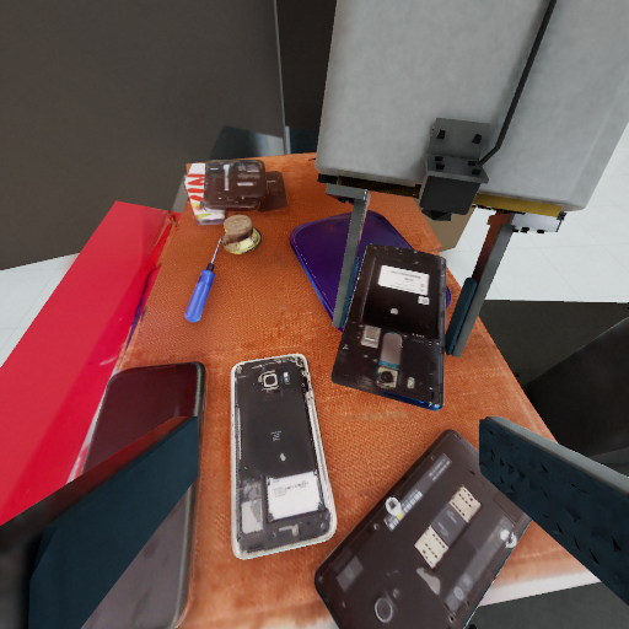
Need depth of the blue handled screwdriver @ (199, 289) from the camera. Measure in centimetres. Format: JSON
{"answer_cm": 30.4}
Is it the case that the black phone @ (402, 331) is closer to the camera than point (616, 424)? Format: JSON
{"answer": true}
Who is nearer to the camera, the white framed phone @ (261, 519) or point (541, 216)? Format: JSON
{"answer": "point (541, 216)"}
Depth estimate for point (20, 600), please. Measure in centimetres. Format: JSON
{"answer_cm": 4.0}
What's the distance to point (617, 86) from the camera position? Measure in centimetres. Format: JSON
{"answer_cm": 13.0}
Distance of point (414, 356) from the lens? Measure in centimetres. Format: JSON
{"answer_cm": 20.2}
